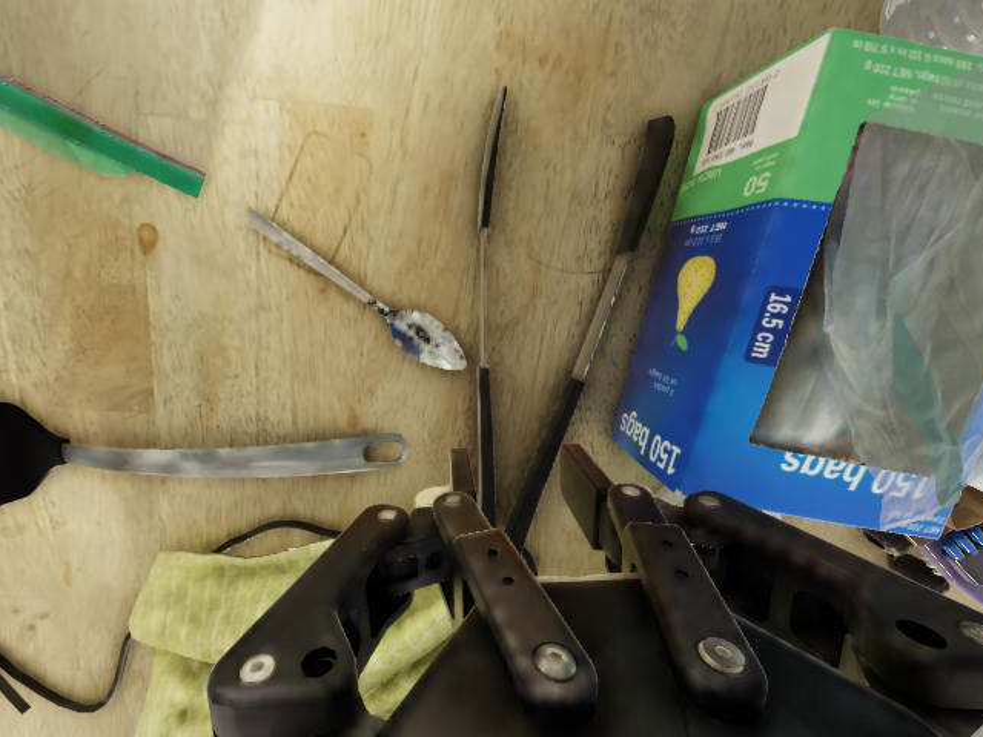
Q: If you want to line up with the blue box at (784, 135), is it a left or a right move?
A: right
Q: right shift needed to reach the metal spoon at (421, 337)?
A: no
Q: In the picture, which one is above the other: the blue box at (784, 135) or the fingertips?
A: the blue box at (784, 135)
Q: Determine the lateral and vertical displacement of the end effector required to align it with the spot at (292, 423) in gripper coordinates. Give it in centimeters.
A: 12.0 cm to the left; 1.5 cm down
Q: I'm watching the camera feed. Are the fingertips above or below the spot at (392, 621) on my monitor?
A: above
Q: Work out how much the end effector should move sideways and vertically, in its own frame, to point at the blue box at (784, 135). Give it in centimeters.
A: 11.2 cm to the right; 13.1 cm up
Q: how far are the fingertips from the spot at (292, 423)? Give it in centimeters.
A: 15.7 cm
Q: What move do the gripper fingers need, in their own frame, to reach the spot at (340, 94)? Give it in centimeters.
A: 8.1 cm to the left; 17.2 cm up; 10.1 cm forward
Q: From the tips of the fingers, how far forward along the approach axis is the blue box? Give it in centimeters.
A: 3.0 cm
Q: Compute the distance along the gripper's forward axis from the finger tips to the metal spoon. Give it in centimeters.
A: 9.9 cm
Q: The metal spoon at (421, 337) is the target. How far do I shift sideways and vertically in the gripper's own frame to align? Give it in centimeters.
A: 3.8 cm to the left; 4.0 cm up
